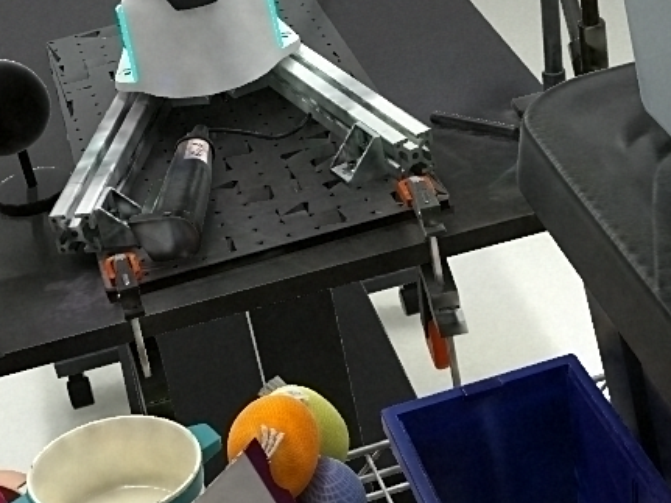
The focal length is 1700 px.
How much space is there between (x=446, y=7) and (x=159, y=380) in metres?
0.660

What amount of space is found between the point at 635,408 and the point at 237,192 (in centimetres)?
61.1

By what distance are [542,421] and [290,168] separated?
1.800 ft

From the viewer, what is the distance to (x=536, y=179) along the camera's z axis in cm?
101.8

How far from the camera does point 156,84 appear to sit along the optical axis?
165.3 centimetres

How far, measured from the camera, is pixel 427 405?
107.4 centimetres

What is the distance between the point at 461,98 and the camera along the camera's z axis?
1680 millimetres

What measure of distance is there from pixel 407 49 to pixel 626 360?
2.760ft

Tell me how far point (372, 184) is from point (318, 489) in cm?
45.2

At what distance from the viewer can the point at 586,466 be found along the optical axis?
108.9 cm

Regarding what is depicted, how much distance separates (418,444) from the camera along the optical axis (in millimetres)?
1084

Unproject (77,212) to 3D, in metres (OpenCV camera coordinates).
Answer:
(-0.226, -0.034, 1.495)

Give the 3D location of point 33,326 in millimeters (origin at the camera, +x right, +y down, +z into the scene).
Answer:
(-254, 63, 1442)

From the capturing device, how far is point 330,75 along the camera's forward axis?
1.651 meters

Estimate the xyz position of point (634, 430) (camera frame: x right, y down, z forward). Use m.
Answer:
(0.188, 0.112, 1.063)

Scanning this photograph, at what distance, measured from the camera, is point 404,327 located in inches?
108.40

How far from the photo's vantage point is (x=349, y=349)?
7.848 feet

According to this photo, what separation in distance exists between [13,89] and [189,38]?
0.698 ft
